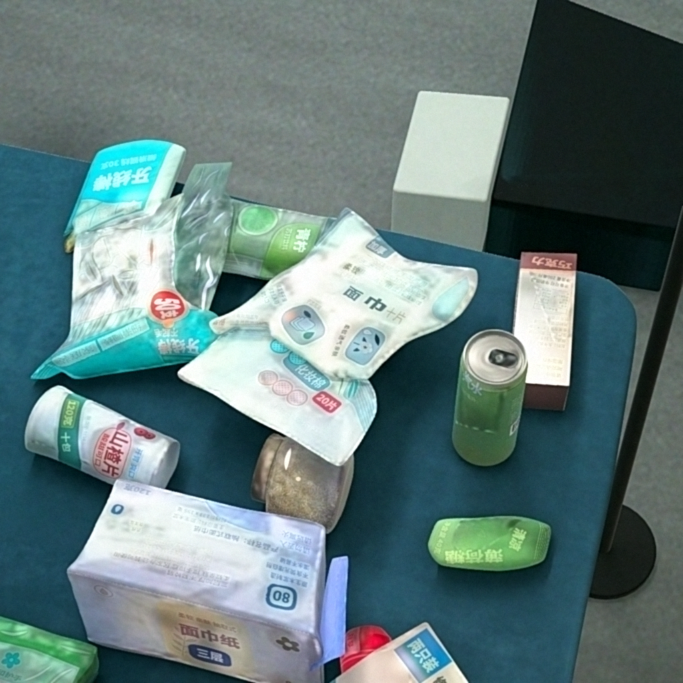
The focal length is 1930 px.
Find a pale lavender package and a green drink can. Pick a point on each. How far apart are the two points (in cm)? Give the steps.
Pale lavender package: at (149, 585), depth ≈ 154.0 cm
Green drink can: at (503, 361), depth ≈ 160.6 cm
Offset across the image ≈ 33.8 cm
Depth offset = 160.6 − 154.0 = 6.6 cm
Distance = √(offset across the image² + depth offset²) = √(33.8² + 6.6²) = 34.4 cm
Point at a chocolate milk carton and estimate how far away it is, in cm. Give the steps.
Pixel: (539, 331)
Opposite edges: (538, 408), (547, 253)
Size in pixels = √((547 − 538)² + (408 − 253)²) = 155 px
Physical size ≈ 14.7 cm
Depth = focal length × physical size ÷ size in pixels = 1930 × 14.7 ÷ 155 = 183.0 cm
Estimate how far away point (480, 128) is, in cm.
267.5
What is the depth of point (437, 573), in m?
1.664
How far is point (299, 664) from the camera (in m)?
1.558
